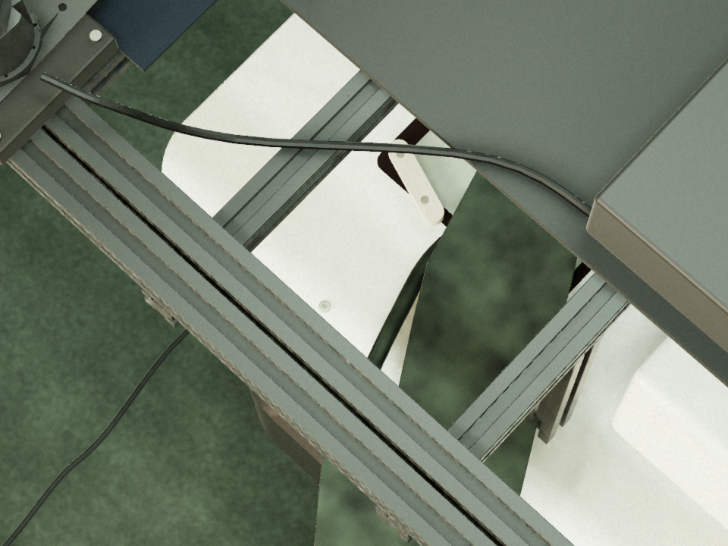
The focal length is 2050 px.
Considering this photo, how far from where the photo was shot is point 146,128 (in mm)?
2271

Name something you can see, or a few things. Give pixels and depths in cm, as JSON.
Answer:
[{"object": "cable", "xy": [541, 180], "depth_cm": 140.8}]

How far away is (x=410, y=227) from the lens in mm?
1729

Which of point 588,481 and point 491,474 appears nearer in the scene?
point 491,474

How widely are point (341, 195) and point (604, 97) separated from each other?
363 millimetres

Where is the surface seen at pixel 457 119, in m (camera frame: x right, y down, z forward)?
(0.065, -0.107, 1.428)

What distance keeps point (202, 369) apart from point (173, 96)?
316mm

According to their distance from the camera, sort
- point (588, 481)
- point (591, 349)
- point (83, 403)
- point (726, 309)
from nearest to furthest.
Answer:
point (726, 309), point (591, 349), point (588, 481), point (83, 403)

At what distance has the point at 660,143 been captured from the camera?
134.8cm

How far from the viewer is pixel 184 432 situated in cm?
217.2

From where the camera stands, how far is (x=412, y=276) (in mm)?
1702

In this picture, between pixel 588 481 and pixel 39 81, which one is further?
pixel 588 481

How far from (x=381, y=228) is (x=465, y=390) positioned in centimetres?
16.6

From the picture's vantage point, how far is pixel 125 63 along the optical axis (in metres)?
1.445

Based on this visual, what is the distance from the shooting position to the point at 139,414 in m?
2.178

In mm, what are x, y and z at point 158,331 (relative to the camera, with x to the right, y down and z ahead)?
(-221, 63, 2204)

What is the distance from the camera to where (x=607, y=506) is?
5.444 feet

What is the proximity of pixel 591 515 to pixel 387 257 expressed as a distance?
27.3 cm
